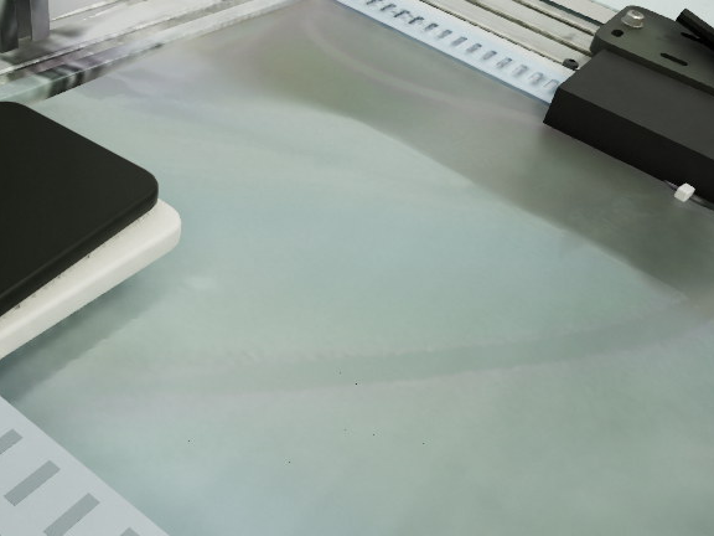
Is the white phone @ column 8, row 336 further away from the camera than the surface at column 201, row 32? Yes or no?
No

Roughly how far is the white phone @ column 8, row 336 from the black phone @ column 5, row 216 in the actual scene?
4.0 cm

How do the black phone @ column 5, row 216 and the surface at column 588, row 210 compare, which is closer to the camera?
The black phone @ column 5, row 216

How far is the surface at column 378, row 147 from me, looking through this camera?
39.2 cm

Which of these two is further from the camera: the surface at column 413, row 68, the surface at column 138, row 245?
The surface at column 413, row 68

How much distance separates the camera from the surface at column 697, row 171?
40.8 cm

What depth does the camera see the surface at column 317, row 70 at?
43.5 cm

